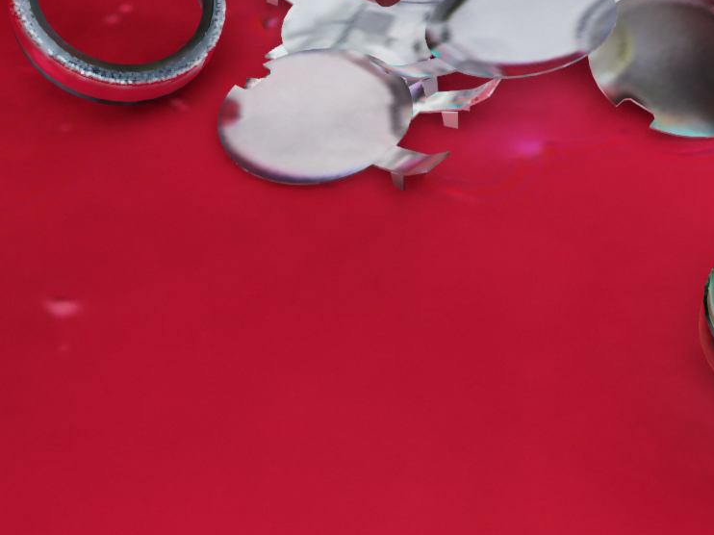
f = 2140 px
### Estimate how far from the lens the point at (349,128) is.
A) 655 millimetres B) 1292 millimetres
A

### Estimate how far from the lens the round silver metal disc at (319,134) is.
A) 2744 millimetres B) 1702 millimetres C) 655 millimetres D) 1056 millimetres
C

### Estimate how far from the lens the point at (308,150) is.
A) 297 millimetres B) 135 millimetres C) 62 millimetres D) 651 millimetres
D

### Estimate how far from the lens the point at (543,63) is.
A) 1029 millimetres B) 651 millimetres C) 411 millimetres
B

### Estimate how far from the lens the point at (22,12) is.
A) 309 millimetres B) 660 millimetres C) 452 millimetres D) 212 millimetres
B

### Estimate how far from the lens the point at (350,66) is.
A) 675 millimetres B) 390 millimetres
A

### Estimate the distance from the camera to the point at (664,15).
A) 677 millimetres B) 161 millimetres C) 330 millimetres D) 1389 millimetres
A

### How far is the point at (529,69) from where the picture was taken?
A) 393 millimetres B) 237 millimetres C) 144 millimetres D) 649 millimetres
D

